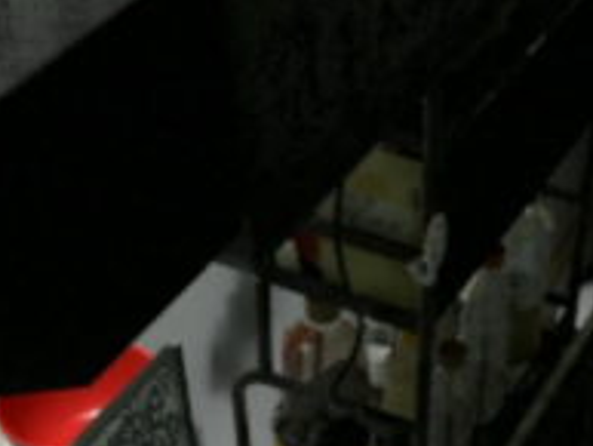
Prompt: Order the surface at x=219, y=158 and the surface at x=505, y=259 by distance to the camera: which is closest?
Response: the surface at x=219, y=158

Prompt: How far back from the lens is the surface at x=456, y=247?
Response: approximately 1123 millimeters

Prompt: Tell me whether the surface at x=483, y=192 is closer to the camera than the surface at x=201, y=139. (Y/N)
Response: N

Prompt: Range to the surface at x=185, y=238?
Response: approximately 718 millimeters

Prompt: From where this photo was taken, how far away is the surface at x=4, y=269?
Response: approximately 599 millimeters

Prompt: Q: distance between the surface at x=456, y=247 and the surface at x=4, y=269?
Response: approximately 577 millimeters

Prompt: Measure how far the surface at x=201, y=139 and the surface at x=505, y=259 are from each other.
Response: approximately 684 millimeters

